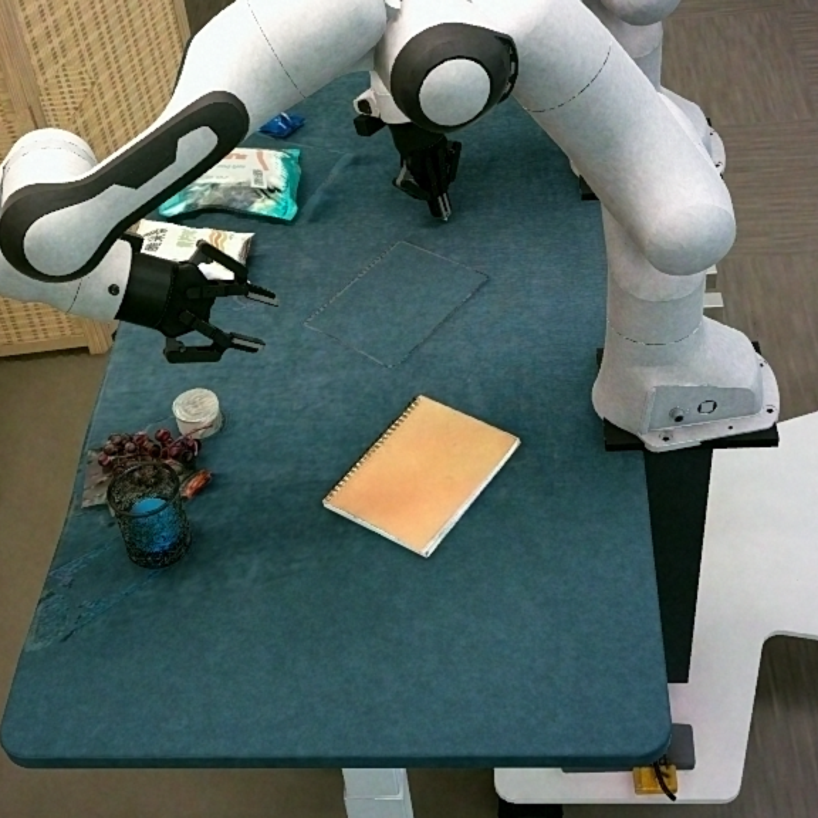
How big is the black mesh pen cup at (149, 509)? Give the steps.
Physical size ≈ 13.0 cm
Edges: (134, 463), (168, 565)
Size in pixels = √((168 − 134)² + (565 − 463)²) = 108 px
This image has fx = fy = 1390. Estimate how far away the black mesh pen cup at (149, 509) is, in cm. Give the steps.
Depth = focal length × physical size / size in pixels = 1390 × 13.0 / 108 = 167.3 cm
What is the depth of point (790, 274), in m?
2.954
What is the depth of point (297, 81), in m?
1.291
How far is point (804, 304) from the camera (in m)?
2.885
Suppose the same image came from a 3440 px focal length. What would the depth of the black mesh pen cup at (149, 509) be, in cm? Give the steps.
Depth = focal length × physical size / size in pixels = 3440 × 13.0 / 108 = 414.1 cm
